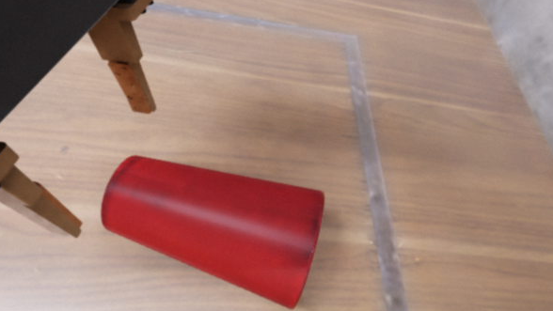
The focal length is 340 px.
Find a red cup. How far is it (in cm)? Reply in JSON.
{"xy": [269, 237], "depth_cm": 19.5}
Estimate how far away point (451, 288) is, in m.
0.275
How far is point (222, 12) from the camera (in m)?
0.410
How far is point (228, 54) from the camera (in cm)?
37.4
